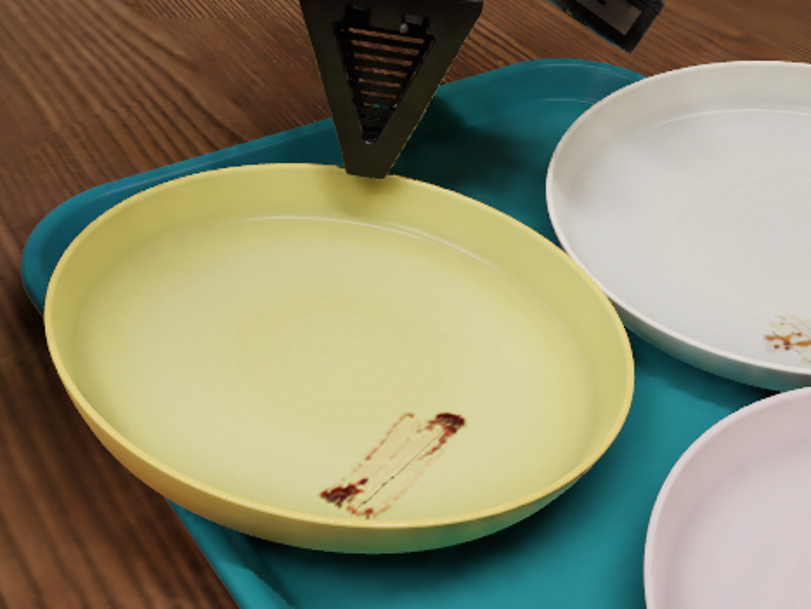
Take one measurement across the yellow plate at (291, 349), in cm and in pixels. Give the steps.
Real size ≈ 18.3 cm
Edge pixels: (45, 313), (630, 405)
Size in pixels = √((630 - 45)² + (405 - 313)²) = 592 px
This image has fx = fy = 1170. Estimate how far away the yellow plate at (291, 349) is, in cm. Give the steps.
Depth = focal length · real size / size in pixels = 1170 · 18.3 / 592 = 36.2 cm
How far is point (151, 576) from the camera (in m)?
0.320
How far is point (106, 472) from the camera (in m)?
0.351
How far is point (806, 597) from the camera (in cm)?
31.8
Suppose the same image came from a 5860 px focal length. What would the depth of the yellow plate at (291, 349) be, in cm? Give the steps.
Depth = focal length · real size / size in pixels = 5860 · 18.3 / 592 = 181.1 cm
